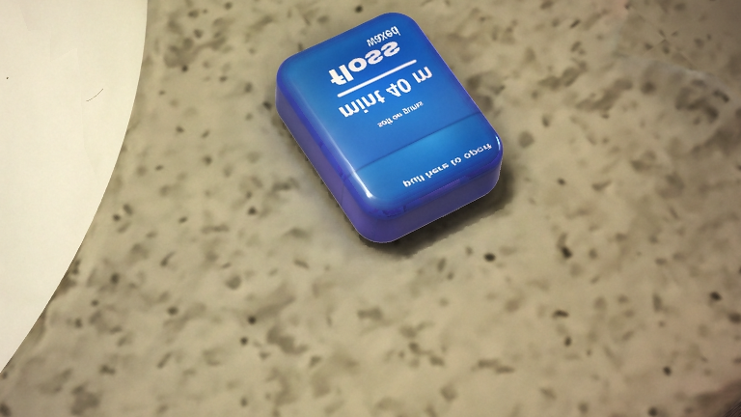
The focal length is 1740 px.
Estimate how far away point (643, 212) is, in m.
0.439
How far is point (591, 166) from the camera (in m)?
0.444
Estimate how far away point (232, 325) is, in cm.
41.5
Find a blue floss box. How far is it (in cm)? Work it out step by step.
Location: (375, 80)
Edge pixels: (330, 38), (448, 213)
Apparent size = √((448 - 330)² + (213 - 38)²) = 211 px
Physical size ≈ 5.3 cm
Depth = focal length · physical size / apparent size = 1740 · 5.3 / 211 = 43.7 cm
